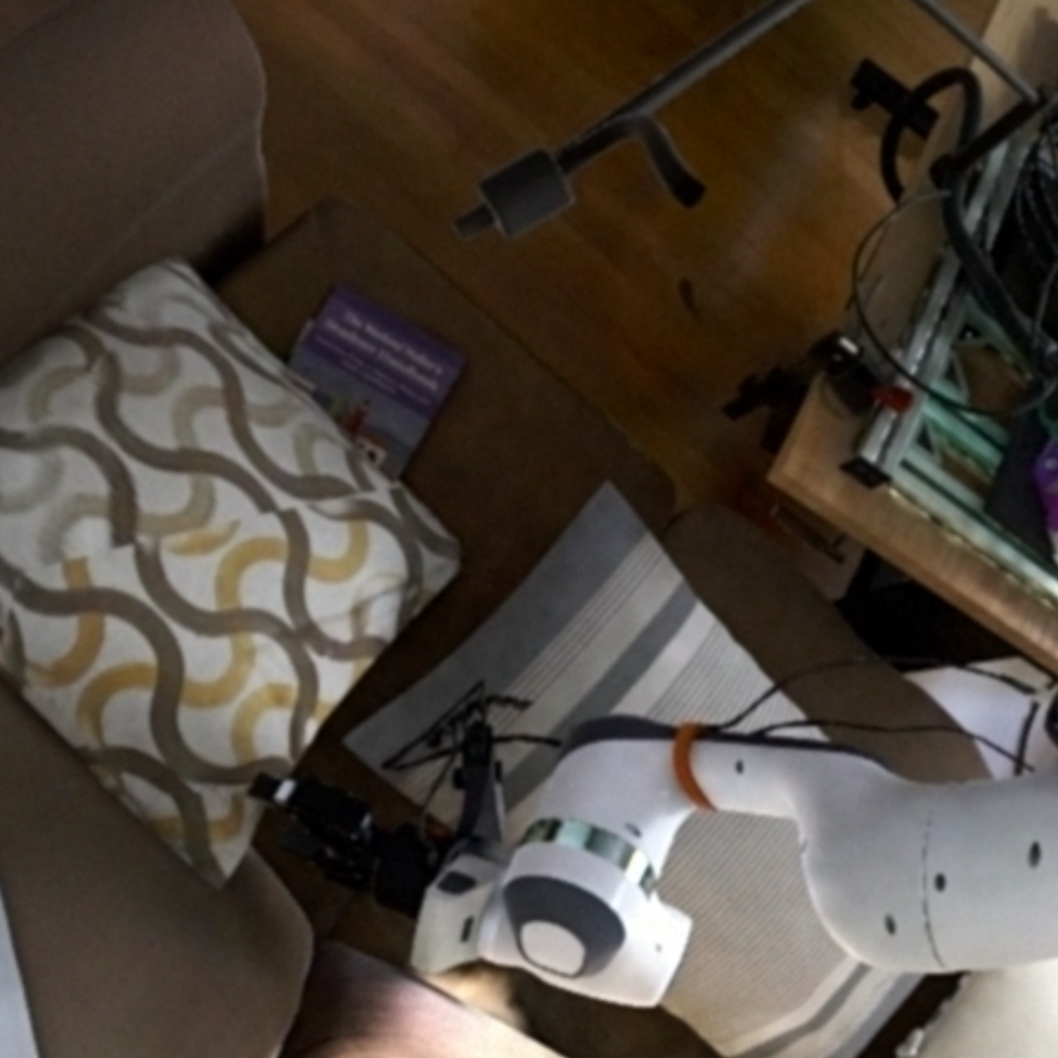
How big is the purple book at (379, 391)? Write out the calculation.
Actual span ≈ 16.3 cm
Endpoints: (296, 342), (430, 421)
Span in the image = sqrt((430 - 296)^2 + (421 - 342)^2) = 156 px
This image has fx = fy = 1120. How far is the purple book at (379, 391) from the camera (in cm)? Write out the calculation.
Distance from the camera = focal length * actual span / span in the image = 1120 * 16.3 / 156 = 117.0 cm
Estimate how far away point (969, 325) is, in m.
1.041
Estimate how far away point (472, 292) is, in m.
1.721
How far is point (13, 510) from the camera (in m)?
0.833
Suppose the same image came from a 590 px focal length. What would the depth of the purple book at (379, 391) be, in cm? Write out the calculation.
Distance from the camera = focal length * actual span / span in the image = 590 * 16.3 / 156 = 61.6 cm
